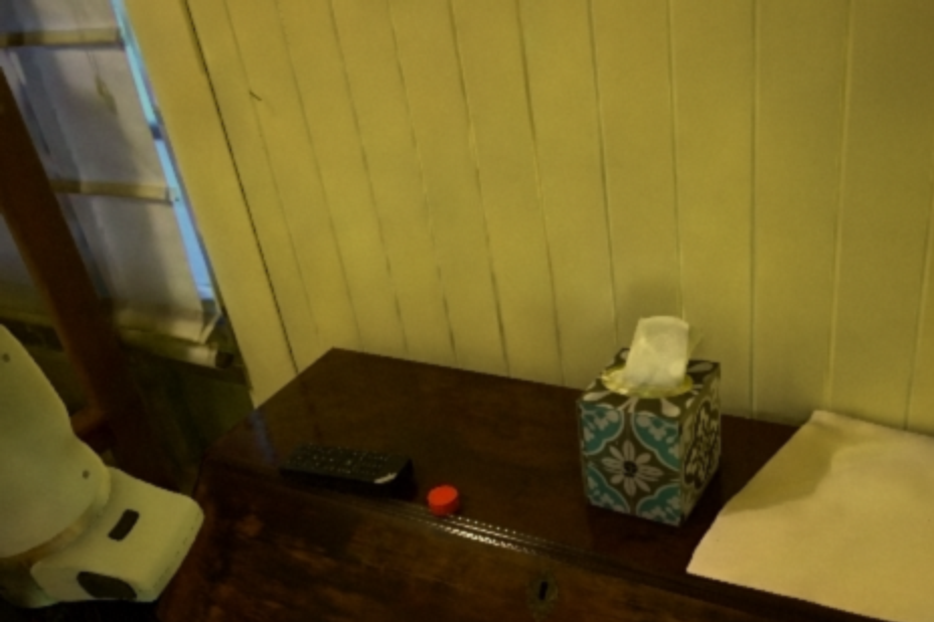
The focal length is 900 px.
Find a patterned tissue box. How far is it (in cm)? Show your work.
Pixel: (625, 457)
Edge pixels: (648, 318), (648, 518)
Size in pixels = 518 - 318 = 200 px
Real size ~ 20.4 cm
Depth = focal length * real size / size in pixels = 900 * 20.4 / 200 = 91.8 cm
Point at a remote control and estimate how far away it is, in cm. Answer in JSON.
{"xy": [343, 461], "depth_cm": 104.9}
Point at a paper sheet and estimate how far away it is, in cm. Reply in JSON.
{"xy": [850, 496], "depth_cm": 90.8}
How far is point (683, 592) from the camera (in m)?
0.841
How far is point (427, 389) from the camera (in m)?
1.201
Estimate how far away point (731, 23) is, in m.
0.853
